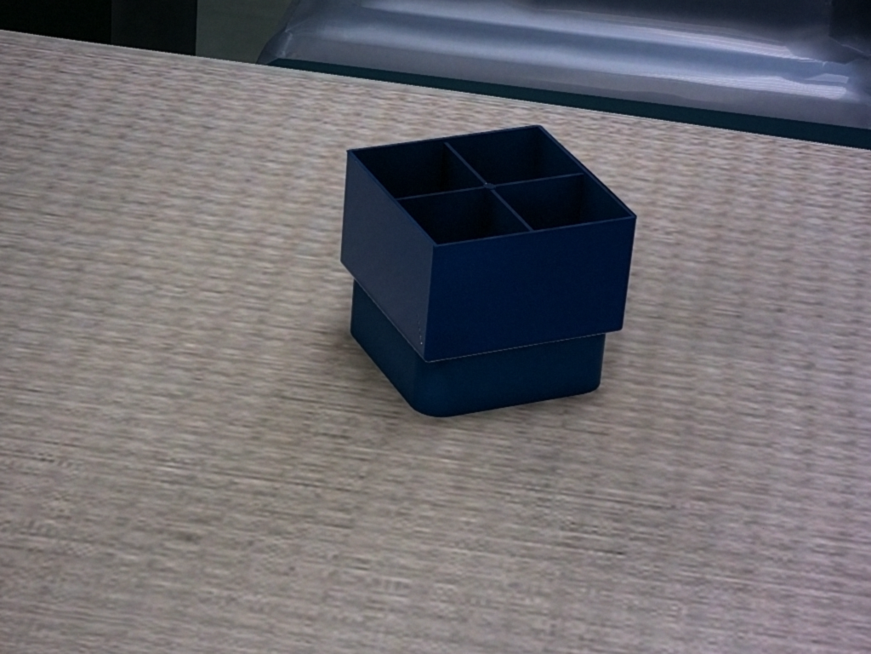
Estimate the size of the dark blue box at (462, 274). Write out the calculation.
Actual span ≈ 8.6 cm
Edge pixels: (353, 289), (632, 252)
Span in the image = √((632 − 353)² + (289 − 252)²) = 281 px
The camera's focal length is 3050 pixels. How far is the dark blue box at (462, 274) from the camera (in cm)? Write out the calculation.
Depth = focal length × actual span ÷ span in the image = 3050 × 8.6 ÷ 281 = 93.3 cm
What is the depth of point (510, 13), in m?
1.227
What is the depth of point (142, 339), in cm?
89.3
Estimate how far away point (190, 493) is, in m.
0.821
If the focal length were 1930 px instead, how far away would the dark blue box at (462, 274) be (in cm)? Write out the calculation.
Depth = focal length × actual span ÷ span in the image = 1930 × 8.6 ÷ 281 = 59.1 cm
